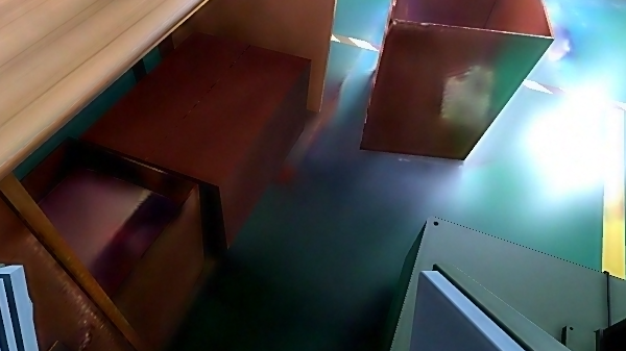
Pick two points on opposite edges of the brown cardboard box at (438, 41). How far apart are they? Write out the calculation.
Real size: about 38.8 cm
Endpoints: (385, 30), (538, 62)
Size in the image = sqrt((538 - 385)^2 + (62 - 30)^2) = 156 px
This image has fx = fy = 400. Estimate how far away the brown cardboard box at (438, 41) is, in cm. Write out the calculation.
Distance from the camera = focal length * real size / size in the image = 400 * 38.8 / 156 = 99.5 cm
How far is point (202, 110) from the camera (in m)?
1.139
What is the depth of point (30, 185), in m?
0.992
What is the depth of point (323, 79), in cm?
145.3
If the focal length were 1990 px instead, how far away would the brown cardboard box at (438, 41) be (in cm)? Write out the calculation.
Distance from the camera = focal length * real size / size in the image = 1990 * 38.8 / 156 = 494.9 cm
